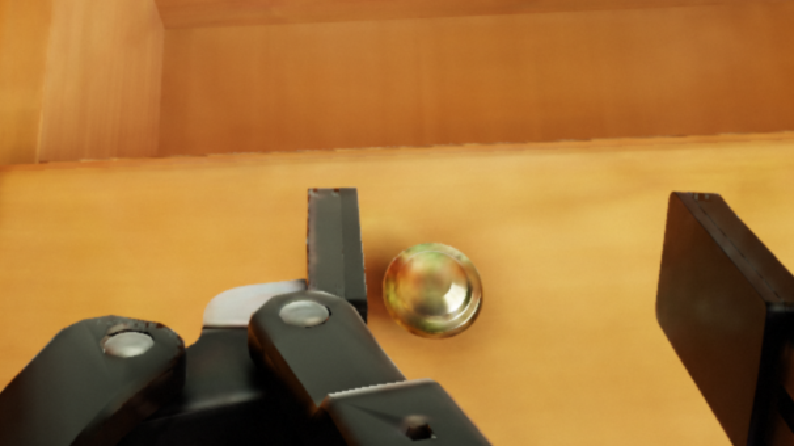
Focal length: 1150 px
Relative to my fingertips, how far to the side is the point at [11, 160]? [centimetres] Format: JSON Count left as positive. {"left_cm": 10.6}
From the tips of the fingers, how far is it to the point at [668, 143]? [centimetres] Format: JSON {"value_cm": 11.0}
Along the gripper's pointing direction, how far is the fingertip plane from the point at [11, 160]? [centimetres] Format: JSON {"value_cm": 12.3}
